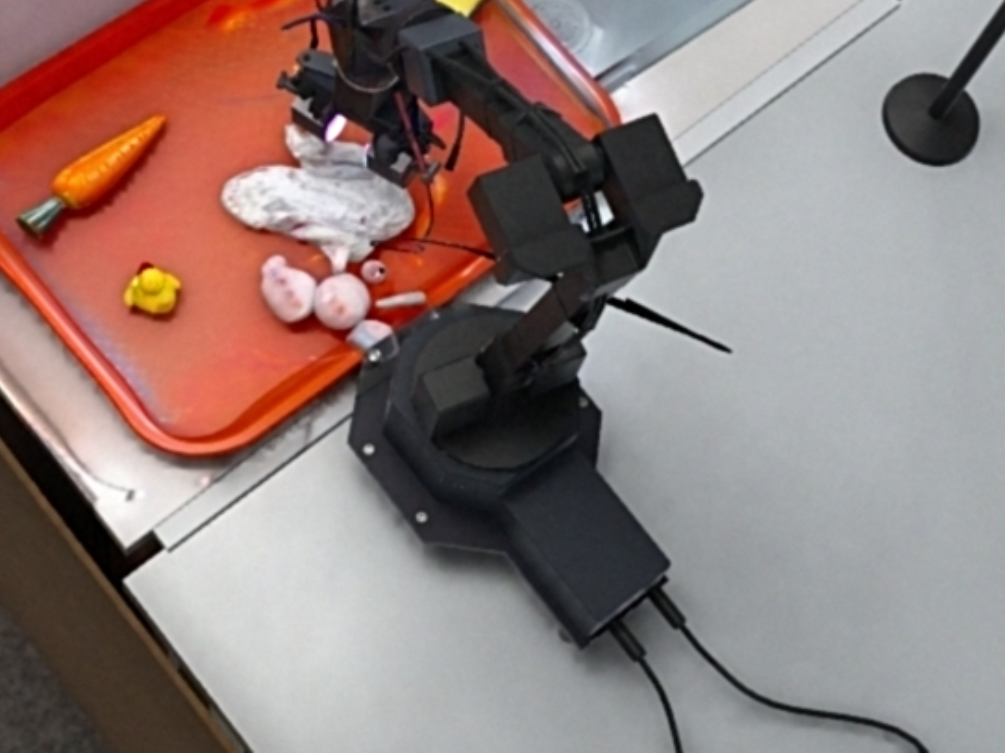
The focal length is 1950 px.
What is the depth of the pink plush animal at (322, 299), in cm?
127.0
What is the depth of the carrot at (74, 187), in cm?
130.8
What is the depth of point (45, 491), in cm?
152.6
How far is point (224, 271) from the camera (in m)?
1.307
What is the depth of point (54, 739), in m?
1.851
